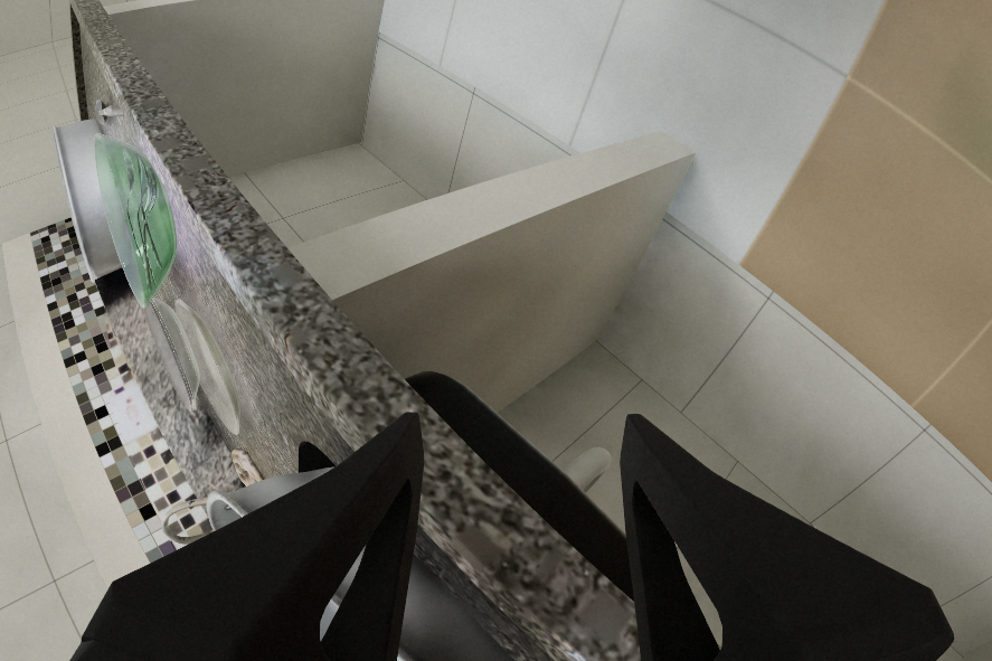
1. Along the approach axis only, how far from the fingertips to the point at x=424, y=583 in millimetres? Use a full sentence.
Counting only the direction the gripper points, the point at x=424, y=583 is ahead of the jaw tips by 165 millimetres.
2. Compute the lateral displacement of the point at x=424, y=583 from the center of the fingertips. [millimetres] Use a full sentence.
Compared with the fingertips, the point at x=424, y=583 sits off to the side by 73 millimetres to the left.
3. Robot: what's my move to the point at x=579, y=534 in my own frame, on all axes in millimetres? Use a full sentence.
In gripper coordinates, the offset from the fingertips to the point at x=579, y=534 is 60 millimetres to the right, 332 millimetres down and 238 millimetres forward.
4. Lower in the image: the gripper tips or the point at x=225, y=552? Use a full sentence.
In the image, the point at x=225, y=552 appears lower than the gripper tips.
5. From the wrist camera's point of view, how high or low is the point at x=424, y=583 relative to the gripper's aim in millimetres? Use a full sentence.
According to the wrist camera, the point at x=424, y=583 sits relative to the claw's center line at 313 millimetres down.
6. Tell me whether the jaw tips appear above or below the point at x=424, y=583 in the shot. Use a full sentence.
The jaw tips appear above the point at x=424, y=583 in the shot.
